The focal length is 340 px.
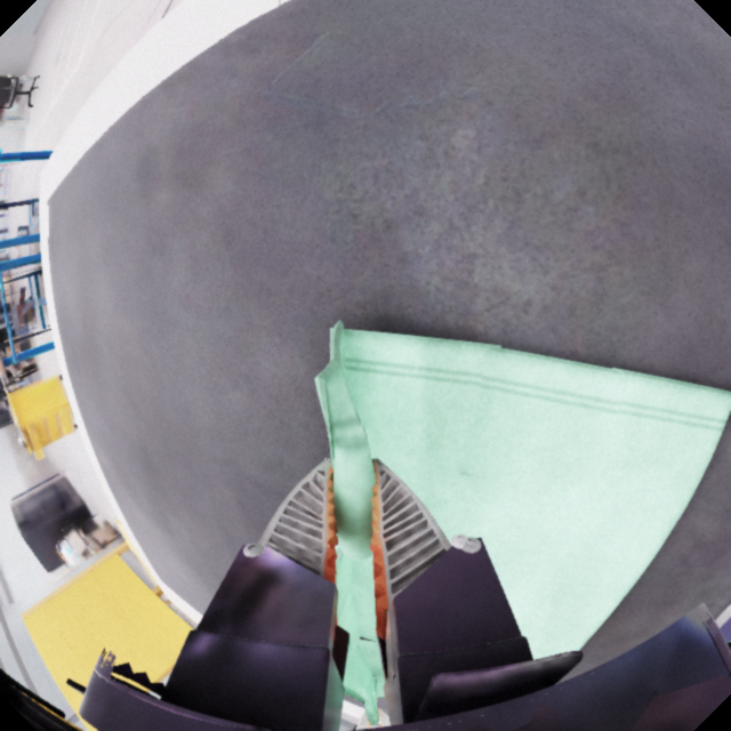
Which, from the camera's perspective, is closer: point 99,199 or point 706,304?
point 706,304

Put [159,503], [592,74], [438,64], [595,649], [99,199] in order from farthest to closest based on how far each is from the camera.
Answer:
[159,503]
[99,199]
[595,649]
[438,64]
[592,74]

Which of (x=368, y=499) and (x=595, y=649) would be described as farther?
(x=595, y=649)

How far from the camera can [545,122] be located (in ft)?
0.34

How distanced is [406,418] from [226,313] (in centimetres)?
14.1

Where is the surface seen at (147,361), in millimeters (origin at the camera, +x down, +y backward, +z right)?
(-4, -295, -221)

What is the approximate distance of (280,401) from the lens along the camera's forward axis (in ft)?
0.72

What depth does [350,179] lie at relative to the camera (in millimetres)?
152

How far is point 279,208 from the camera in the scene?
6.87 inches

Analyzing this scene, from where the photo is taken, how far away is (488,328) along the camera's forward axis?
0.479 feet

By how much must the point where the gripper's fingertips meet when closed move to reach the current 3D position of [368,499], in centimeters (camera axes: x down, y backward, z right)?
(0.0, 1.7, 0.4)

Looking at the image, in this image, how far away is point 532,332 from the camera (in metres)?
0.14

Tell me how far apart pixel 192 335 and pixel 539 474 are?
0.842ft

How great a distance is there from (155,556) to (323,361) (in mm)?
767

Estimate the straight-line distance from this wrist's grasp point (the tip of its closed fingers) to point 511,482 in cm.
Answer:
9.9

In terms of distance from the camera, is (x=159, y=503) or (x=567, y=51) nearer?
(x=567, y=51)

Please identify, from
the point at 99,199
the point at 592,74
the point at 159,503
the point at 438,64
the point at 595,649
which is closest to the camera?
the point at 592,74

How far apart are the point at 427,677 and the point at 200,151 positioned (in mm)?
282

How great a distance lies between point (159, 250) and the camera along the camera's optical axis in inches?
9.33

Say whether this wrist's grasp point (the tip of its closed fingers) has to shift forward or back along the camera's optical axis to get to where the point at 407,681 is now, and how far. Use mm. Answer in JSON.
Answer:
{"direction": "back", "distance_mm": 68}

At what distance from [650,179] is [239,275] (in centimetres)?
23.1

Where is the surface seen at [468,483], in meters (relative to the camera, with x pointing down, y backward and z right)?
(0.063, -0.167, 0.055)

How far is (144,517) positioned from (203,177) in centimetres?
61.3

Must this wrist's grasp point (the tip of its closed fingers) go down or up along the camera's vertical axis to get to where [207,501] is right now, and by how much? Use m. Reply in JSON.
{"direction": "down", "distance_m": 0.115}

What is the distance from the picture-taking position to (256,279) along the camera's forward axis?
0.20 m

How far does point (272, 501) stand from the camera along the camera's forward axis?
0.26 meters

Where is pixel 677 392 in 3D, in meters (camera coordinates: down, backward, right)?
(0.012, -0.106, 0.140)
